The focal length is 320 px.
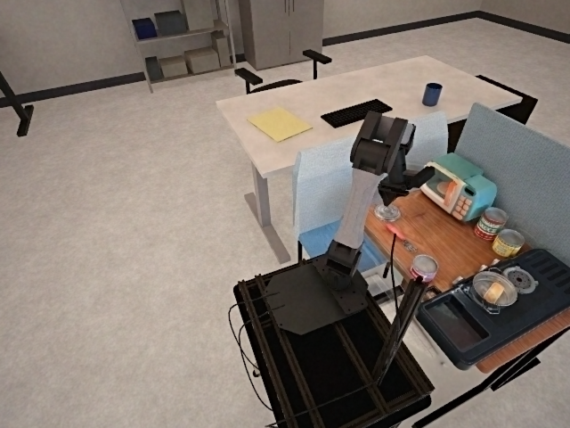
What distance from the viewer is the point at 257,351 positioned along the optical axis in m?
0.857

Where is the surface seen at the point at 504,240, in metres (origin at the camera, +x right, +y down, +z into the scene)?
(0.653, 0.078, 0.965)

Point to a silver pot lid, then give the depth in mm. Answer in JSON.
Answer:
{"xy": [383, 210], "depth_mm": 1117}

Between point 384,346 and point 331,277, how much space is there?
0.248 meters

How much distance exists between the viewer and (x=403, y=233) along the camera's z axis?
1.060 meters

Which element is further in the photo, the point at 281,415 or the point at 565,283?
the point at 565,283

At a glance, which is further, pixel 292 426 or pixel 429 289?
pixel 429 289

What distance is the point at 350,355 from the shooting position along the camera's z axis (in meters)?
0.805

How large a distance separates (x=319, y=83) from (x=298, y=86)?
0.132 metres

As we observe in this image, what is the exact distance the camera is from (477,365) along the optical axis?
2.520 feet

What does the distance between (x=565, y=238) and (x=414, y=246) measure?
39.7cm

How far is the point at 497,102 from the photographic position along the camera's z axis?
5.627 feet

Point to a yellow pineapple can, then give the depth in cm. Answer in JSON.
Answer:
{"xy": [499, 249], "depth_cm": 97.4}

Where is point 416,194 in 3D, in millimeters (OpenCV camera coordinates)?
(482, -70, 1191)

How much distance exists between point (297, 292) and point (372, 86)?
1.463 metres

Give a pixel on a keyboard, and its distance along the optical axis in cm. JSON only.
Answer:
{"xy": [345, 115], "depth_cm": 162.9}

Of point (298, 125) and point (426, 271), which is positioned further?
point (298, 125)

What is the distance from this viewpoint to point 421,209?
44.77 inches

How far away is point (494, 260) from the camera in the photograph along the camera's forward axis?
93.5 cm

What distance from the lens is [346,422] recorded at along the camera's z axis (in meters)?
0.736
